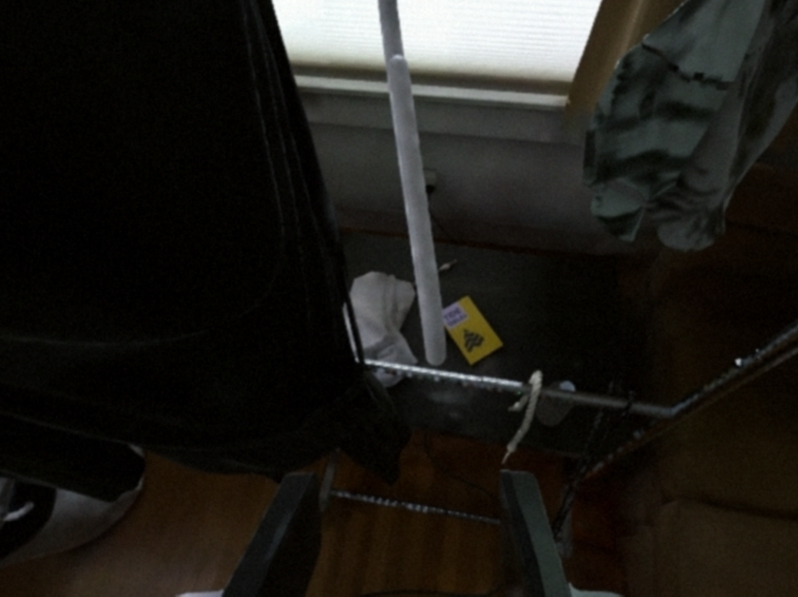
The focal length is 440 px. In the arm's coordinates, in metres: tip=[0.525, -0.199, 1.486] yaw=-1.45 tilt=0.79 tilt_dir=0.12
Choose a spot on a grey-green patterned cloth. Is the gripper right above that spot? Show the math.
Grey-green patterned cloth: pixel (737, 35)
Spot straight below the gripper: (442, 554)
Offset right in the image: about 0.128 m
Offset up in the image: about 0.163 m
Image right, in the arm's axes = (cos(yaw), sin(yaw)) = (cos(-1.45), sin(-1.45)) = (0.121, -0.993)
Image up, in the arm's axes = (-sin(yaw), cos(yaw)) = (0.993, 0.121)
Move = offset right * image right + offset up * image up = 0.128 * (0.121, -0.993) + 0.163 * (0.993, 0.121) = (0.177, -0.107) m
Goal = tip + move = (0.525, -0.199) + (0.177, -0.107) = (0.702, -0.306) m
Length of the move = sqrt(0.177^2 + (-0.107)^2) = 0.207 m
Lined up (within 0.02 m)? 0.207 >= 0.02, so no
